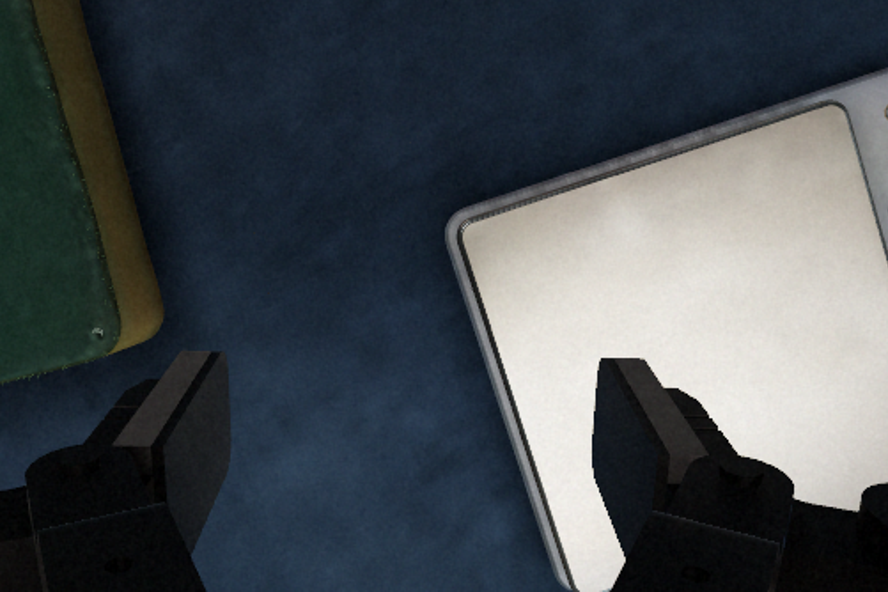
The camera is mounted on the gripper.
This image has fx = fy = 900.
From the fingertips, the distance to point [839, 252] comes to 0.123 metres.
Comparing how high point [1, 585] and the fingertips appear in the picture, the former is lower.
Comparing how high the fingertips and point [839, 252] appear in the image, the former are lower.
